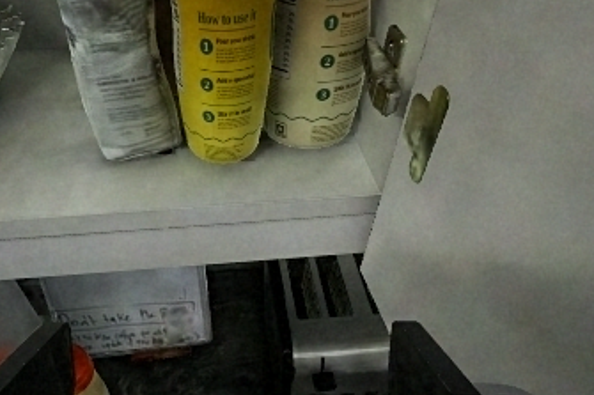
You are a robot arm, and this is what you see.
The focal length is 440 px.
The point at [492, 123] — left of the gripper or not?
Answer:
No.
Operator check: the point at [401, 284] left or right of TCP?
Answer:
Going by the photo, right.
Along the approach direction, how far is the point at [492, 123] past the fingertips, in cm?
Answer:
7.7 cm in the pointing direction.
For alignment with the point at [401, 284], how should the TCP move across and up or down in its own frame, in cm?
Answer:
To line the gripper up with the point at [401, 284] in its own frame, it should move 11.0 cm to the right and 4.1 cm down.
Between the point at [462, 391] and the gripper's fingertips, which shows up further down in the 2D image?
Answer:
In the 2D image, the point at [462, 391] appears further down.
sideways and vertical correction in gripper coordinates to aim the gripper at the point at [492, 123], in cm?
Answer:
You'd move 11.2 cm to the right and 6.4 cm up.
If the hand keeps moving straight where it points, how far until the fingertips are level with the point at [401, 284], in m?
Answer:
The point at [401, 284] is 0.162 m ahead.
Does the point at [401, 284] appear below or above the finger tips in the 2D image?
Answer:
In the 2D image, the point at [401, 284] is above the finger tips.
